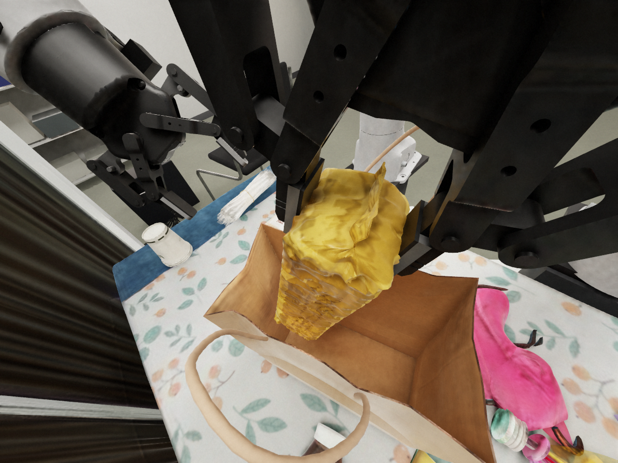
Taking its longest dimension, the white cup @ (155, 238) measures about eleven centimetres.
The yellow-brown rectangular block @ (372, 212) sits seven centimetres from the camera.
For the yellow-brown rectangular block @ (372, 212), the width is five centimetres.
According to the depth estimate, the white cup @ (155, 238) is forty-nine centimetres from the camera.
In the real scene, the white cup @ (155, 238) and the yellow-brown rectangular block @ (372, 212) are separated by fifty-five centimetres, point to point.
